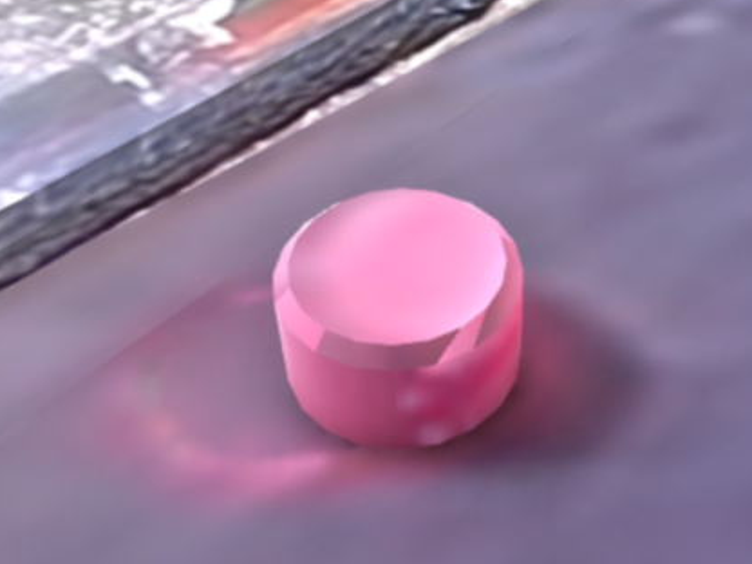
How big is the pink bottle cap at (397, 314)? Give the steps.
True size ≈ 3.2 cm
Endpoints: (397, 188), (397, 449)
Size in pixels = 449 - 188 = 261 px
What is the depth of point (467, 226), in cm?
13.7
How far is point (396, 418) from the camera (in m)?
0.128
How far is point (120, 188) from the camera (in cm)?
137.4
